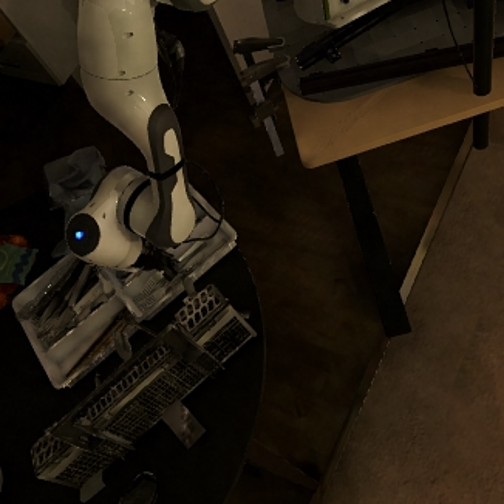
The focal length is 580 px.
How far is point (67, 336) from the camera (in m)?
1.257
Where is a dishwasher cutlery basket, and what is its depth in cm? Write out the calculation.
Location: (91, 435)
Opposite edges: (48, 480), (233, 306)
Size in pixels = sqrt((233 - 48)^2 + (480 - 306)^2) = 254 px
Actual size ≈ 45.1 cm
Depth = focal length * actual size / size in pixels = 580 * 45.1 / 254 = 103.0 cm
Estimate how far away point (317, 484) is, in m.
1.656
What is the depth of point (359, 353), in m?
1.825
